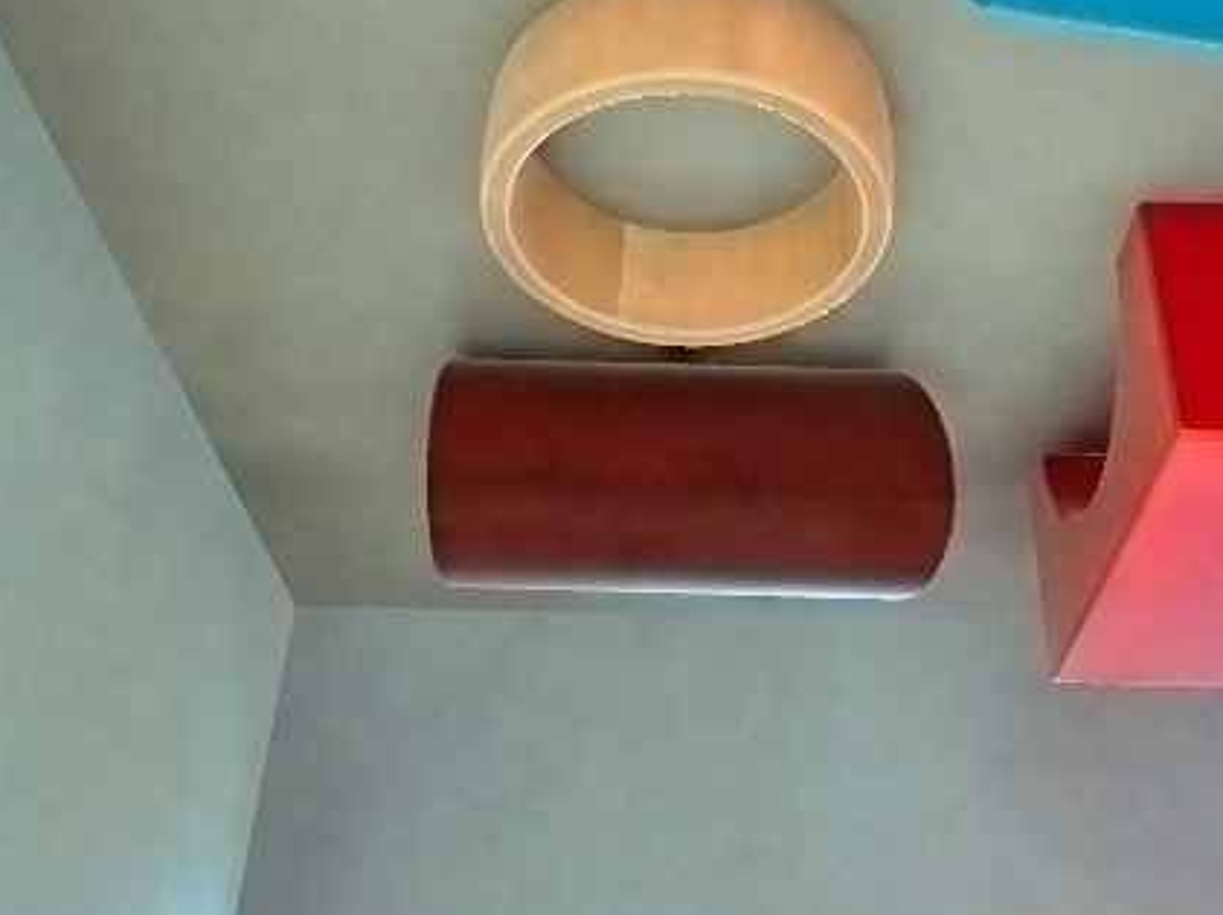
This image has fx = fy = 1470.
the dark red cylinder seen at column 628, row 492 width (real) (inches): 1.1
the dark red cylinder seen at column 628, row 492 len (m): 0.060
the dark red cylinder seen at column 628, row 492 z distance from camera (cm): 16.7
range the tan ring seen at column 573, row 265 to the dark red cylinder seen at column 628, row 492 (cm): 2.8
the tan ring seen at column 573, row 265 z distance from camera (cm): 15.4
